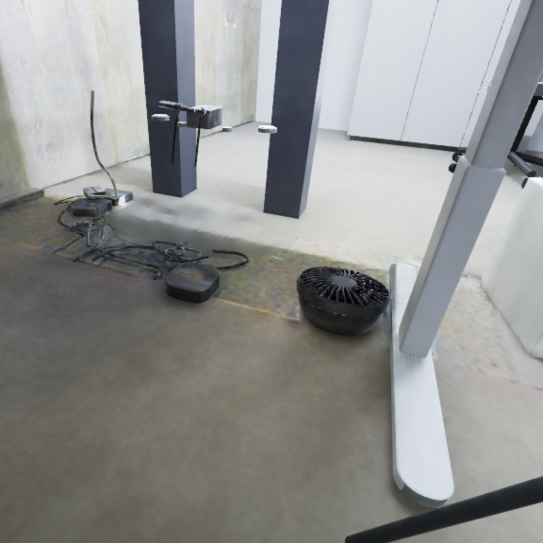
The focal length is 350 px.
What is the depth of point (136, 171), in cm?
181.0
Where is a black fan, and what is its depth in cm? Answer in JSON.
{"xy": [361, 305], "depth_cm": 71.4}
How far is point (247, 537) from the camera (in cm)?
43.5
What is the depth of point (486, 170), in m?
0.497
